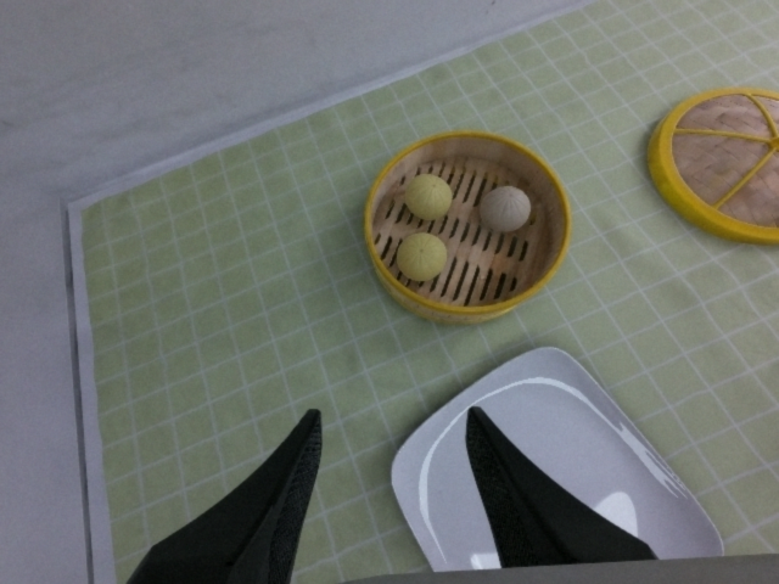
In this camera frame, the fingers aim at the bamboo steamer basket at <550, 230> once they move up.
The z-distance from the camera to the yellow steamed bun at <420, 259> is 11.6 in.
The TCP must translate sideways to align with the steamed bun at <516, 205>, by 5.3 in to the right.
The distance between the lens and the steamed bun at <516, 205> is 11.8 in.
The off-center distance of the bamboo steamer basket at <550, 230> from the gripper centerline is 7.3 in to the right.
